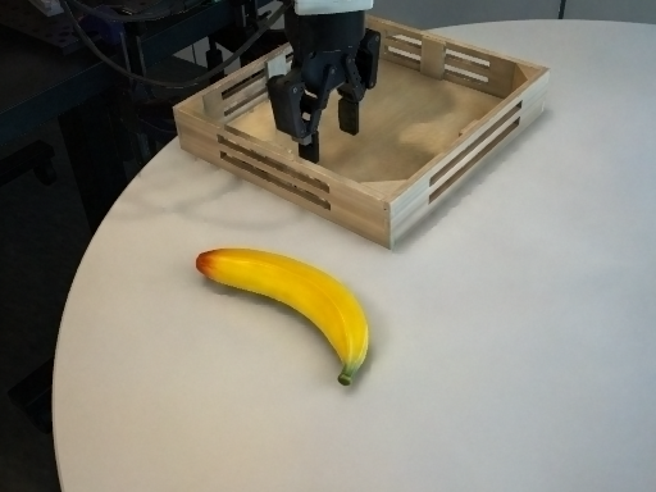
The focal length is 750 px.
- I'm trying to tell which is farther from the camera, the wooden tray located at [379, 165] or the spot at pixel [482, 303].
- the wooden tray located at [379, 165]
- Work out how far the yellow banana located at [335, 314] is from the camera's viewpoint. Report lengths in millimeters.
- roughly 581 millimeters
- Seen from the camera, which is farther off, the spot at pixel [5, 27] or the spot at pixel [278, 488]?
- the spot at pixel [5, 27]
- Between the wooden tray located at [379, 165] and the yellow banana located at [335, 314], how far is it (millimeters)?
- roughly 243 millimeters
- How much distance lies between the spot at pixel [5, 27] and the spot at pixel [33, 277], point to point (millimeters)?
- roughly 976 millimeters
- Now determine: the spot at pixel [82, 212] or the spot at pixel [592, 304], which is farther from the camera?
- the spot at pixel [82, 212]
- Which of these is closer to the viewer: the spot at pixel [270, 227] or the spot at pixel [33, 277]?
- the spot at pixel [270, 227]
